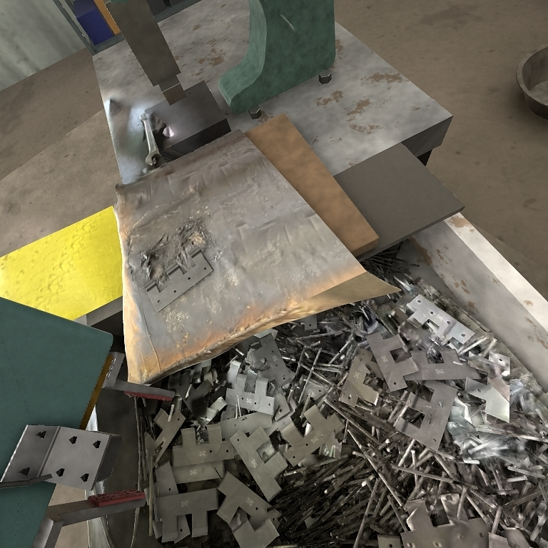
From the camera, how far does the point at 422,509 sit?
32.5cm

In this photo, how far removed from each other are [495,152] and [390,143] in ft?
3.610

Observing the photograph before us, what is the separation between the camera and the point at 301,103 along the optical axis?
0.552 m

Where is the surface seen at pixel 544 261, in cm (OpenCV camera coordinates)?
(97.3, -4.5, 98.2)

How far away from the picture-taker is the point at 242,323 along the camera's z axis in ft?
1.141

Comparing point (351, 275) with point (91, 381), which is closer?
point (91, 381)

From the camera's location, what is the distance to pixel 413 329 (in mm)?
471

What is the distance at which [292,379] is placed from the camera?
18.01 inches

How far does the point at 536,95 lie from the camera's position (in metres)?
1.257

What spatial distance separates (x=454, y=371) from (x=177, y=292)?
0.421 metres

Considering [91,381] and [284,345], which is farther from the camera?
[284,345]

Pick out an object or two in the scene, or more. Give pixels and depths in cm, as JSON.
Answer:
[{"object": "tan sheet", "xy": [175, 210], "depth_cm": 46.4}]

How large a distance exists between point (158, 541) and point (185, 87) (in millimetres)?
876

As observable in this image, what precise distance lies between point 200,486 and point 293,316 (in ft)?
1.031

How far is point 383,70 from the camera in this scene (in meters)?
0.540

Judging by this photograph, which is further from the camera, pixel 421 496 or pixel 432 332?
pixel 432 332

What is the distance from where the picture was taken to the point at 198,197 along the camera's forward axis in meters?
0.458

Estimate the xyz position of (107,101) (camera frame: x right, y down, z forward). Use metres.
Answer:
(-0.428, -0.443, 0.702)
